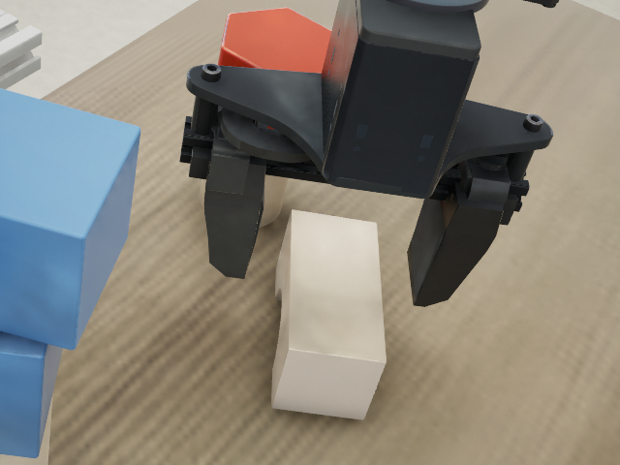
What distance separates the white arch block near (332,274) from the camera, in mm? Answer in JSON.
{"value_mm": 335}

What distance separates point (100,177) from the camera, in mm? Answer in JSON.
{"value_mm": 171}

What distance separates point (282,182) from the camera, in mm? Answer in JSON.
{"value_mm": 379}

